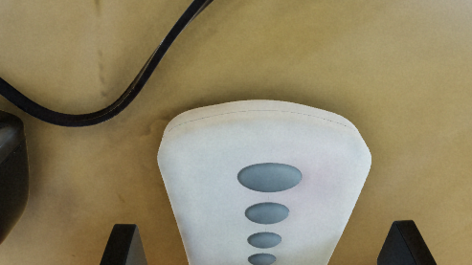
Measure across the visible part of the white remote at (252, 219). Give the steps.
Physical size: about 5.4 cm
Endpoints: (182, 237), (359, 193)
Size in pixels = sqrt((359 - 182)^2 + (237 - 193)^2) = 182 px
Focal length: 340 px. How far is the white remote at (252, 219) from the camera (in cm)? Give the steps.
Depth = focal length * physical size / size in pixels = 340 * 5.4 / 182 = 10.1 cm
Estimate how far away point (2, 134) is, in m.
0.096
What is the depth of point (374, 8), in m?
0.091
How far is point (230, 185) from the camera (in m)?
0.089
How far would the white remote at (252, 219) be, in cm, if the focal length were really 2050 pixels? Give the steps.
Depth = focal length * physical size / size in pixels = 2050 * 5.4 / 182 = 60.8 cm
